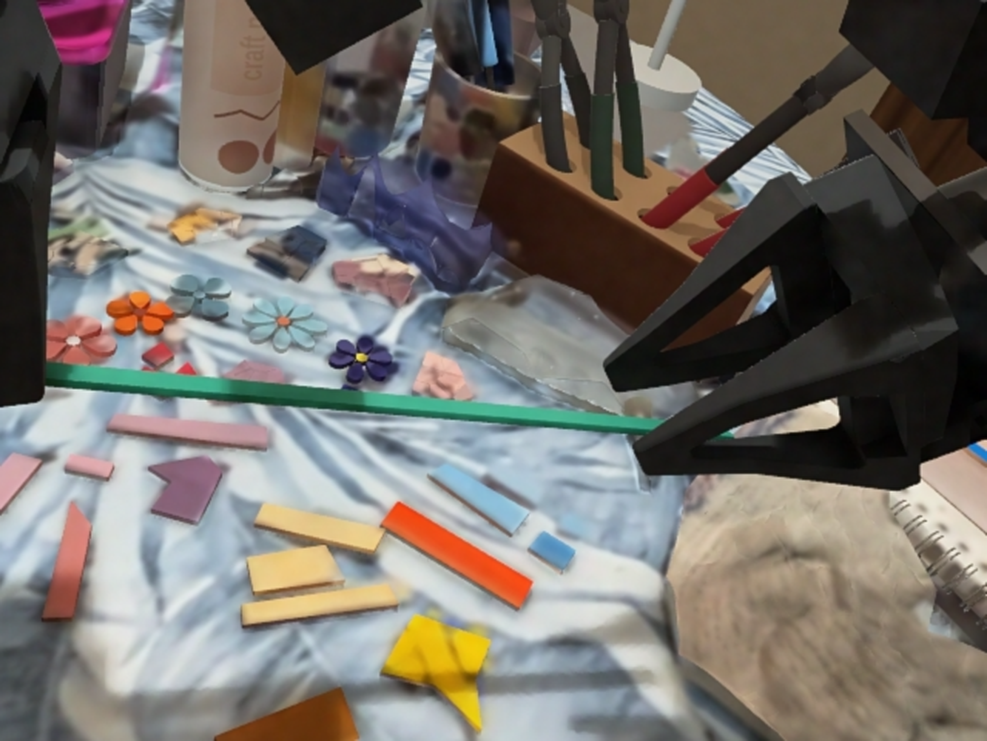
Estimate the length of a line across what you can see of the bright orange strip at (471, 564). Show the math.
Physical span ≈ 7.2 cm
Edge pixels: (387, 514), (525, 597)
Apparent span = √((525 - 387)² + (597 - 514)²) = 161 px
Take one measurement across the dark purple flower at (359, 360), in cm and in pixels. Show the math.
Physical span ≈ 3.1 cm
Edge pixels: (336, 349), (386, 374)
Apparent span = √((386 - 336)² + (374 - 349)²) = 56 px
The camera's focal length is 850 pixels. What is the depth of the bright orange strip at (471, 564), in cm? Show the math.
Depth = focal length · physical span / apparent span = 850 · 7.2 / 161 = 38.0 cm
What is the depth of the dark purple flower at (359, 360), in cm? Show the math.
Depth = focal length · physical span / apparent span = 850 · 3.1 / 56 = 47.1 cm
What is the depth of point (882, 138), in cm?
24.7
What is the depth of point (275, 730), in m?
0.304
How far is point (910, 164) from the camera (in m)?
0.237
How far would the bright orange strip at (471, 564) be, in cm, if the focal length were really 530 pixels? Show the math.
Depth = focal length · physical span / apparent span = 530 · 7.2 / 161 = 23.7 cm
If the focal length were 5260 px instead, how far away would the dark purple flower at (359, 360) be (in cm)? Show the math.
Depth = focal length · physical span / apparent span = 5260 · 3.1 / 56 = 291.2 cm
